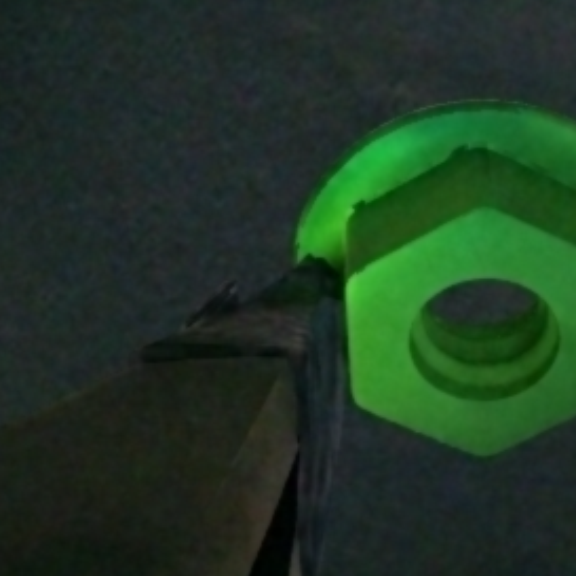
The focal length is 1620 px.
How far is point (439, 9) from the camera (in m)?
0.194
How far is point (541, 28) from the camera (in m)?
0.196
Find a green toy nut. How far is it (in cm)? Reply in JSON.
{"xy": [560, 241], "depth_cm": 13.5}
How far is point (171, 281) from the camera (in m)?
0.216
